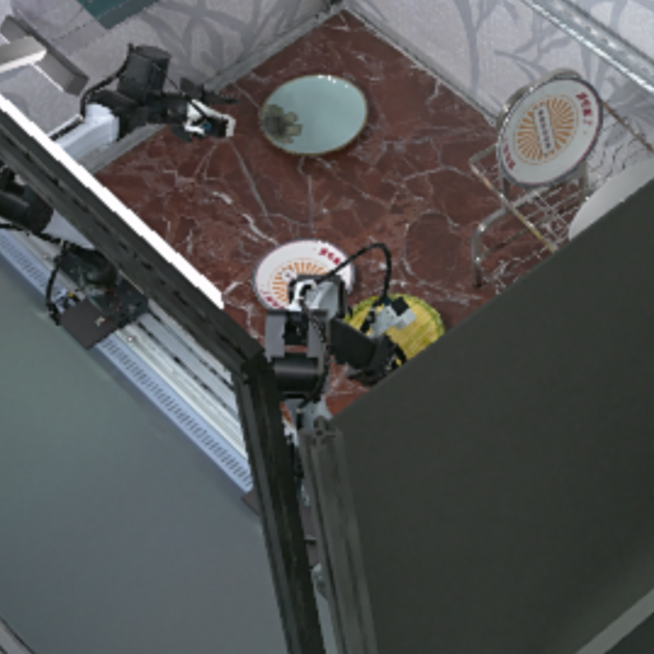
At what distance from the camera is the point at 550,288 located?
304.6 cm

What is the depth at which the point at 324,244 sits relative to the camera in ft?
13.832

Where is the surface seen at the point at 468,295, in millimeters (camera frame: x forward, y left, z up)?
(4138, -242, 54)

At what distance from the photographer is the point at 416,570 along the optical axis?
3.249m

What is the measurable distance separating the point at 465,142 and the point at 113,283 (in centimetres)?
69.5

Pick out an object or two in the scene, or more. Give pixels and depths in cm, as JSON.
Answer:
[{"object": "clear container", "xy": [52, 15], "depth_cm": 417.6}, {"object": "white plate", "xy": [533, 130], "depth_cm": 386.6}, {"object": "light green plate", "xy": [322, 110], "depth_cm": 443.2}]

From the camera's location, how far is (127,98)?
13.160 feet

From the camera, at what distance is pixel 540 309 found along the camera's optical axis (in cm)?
306.2

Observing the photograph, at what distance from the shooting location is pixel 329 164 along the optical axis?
435.9 centimetres

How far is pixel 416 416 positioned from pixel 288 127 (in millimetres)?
1493

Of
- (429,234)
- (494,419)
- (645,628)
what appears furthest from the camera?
(429,234)

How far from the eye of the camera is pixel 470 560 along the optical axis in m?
3.338

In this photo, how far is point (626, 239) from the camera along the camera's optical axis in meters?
3.104

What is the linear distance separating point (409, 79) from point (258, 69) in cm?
28.8

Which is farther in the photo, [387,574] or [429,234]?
[429,234]

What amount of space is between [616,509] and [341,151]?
1.080 meters

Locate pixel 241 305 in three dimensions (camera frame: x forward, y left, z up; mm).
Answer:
(4174, 147, 38)

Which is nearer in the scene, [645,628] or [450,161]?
[645,628]
